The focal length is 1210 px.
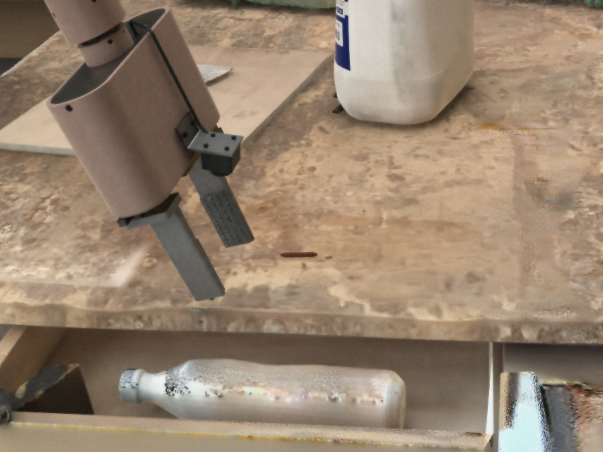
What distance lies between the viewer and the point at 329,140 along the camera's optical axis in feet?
4.31

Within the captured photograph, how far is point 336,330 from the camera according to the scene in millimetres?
982

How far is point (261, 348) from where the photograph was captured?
110.9 cm

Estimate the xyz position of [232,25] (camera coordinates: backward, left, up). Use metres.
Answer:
(-1.734, 0.099, 0.289)

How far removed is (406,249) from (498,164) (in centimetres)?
20.8

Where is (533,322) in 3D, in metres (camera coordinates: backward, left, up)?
(-0.952, -0.182, -0.076)

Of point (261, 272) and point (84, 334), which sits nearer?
point (261, 272)

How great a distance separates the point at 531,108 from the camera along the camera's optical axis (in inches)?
53.90

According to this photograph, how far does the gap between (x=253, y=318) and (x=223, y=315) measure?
0.081ft

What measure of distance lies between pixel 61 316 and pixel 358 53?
0.47 metres

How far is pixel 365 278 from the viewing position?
1.03 m

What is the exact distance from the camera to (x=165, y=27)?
0.89m

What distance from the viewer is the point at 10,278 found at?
106.1 cm

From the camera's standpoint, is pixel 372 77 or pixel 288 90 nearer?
pixel 372 77

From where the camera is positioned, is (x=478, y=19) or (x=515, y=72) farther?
(x=478, y=19)

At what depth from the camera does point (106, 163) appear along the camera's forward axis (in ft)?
2.71

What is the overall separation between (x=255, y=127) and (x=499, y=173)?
0.937 ft
